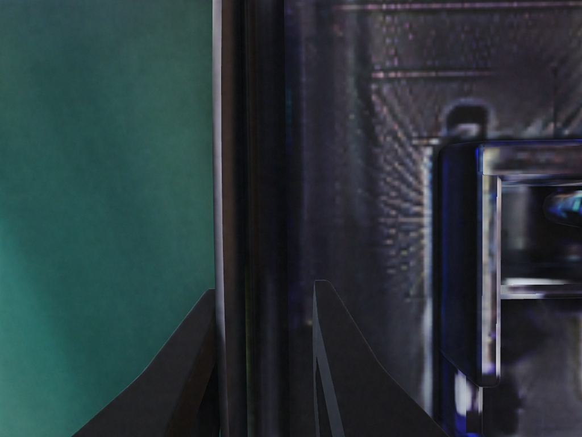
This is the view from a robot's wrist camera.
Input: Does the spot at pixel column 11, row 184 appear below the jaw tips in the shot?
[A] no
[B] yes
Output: A
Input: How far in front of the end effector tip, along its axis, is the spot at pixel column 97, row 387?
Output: 16 mm
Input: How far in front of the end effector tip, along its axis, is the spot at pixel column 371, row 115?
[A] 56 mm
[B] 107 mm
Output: A
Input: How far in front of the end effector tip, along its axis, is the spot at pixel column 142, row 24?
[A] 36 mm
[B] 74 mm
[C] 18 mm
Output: B
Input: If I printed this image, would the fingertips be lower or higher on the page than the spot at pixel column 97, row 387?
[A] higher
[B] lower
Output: A
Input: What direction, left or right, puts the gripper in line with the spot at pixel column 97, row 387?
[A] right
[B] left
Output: B
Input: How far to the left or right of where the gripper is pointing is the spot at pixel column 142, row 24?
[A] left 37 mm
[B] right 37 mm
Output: A
